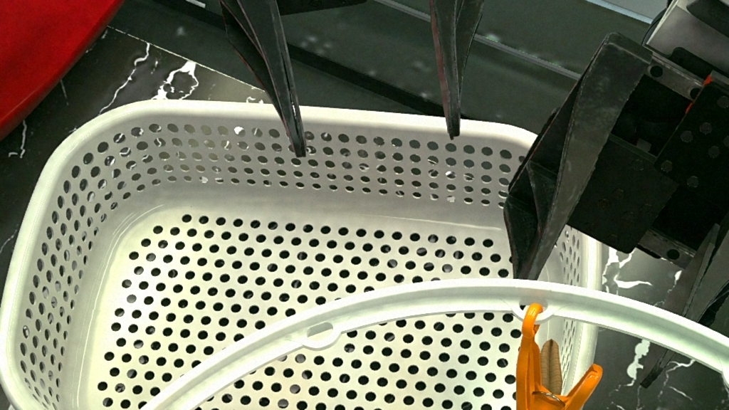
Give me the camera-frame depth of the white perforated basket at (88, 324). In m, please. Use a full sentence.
Measured from the camera, the white perforated basket at (88, 324) is 1.113 metres away.
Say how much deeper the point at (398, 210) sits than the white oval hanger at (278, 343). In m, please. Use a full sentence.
The additional distance from the camera to the point at (398, 210), beyond the white oval hanger at (278, 343), is 0.534 metres.
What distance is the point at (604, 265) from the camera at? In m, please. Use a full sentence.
By my estimate, the point at (604, 265) is 1.104 metres from the camera.
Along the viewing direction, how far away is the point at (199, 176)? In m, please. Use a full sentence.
Looking through the camera, the point at (199, 176) is about 1.140 metres away.
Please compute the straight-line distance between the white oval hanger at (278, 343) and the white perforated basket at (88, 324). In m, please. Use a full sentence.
A string stretched from the white oval hanger at (278, 343) to the white perforated basket at (88, 324) would measure 0.538 metres.
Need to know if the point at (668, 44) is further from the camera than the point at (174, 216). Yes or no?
No.
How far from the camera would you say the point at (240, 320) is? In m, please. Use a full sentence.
The distance from the camera to the point at (240, 320) is 1.109 metres.
